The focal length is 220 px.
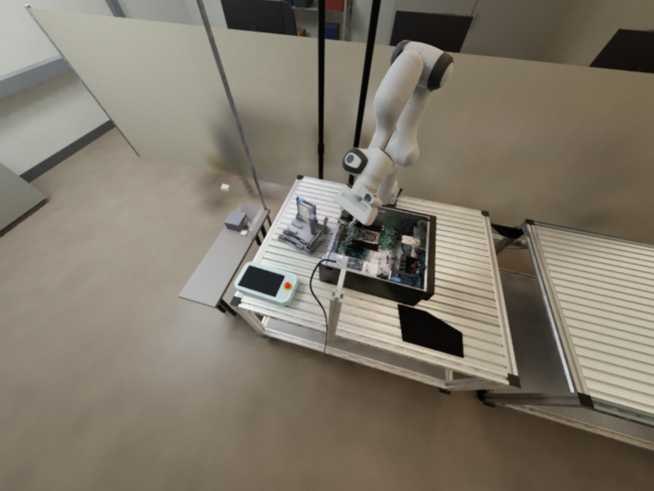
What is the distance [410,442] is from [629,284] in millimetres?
1359

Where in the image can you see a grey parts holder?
[302, 231]

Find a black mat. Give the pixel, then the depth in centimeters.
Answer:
(439, 336), 92.0 centimeters

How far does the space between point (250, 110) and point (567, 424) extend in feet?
9.422

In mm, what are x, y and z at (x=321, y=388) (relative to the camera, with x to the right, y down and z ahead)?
(-34, 891, 1364)

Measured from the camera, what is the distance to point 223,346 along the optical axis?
1.487 m

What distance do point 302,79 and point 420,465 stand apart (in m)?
2.441

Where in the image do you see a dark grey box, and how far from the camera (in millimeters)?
(238, 222), 1537 millimeters

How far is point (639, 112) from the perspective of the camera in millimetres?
1239

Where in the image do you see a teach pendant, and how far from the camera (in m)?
(261, 282), 0.994 m

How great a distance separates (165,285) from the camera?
1.728 metres

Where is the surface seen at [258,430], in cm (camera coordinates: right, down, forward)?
(-38.5, 105.4, 124.3)

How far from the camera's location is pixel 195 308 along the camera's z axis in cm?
163.0

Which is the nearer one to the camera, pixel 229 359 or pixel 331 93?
pixel 229 359

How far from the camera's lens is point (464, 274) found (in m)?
1.092

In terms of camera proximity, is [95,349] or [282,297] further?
[95,349]

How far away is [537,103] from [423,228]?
3.546 ft

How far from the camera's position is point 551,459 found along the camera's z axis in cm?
120.3

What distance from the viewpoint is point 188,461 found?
1166 mm

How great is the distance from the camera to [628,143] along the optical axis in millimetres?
1355
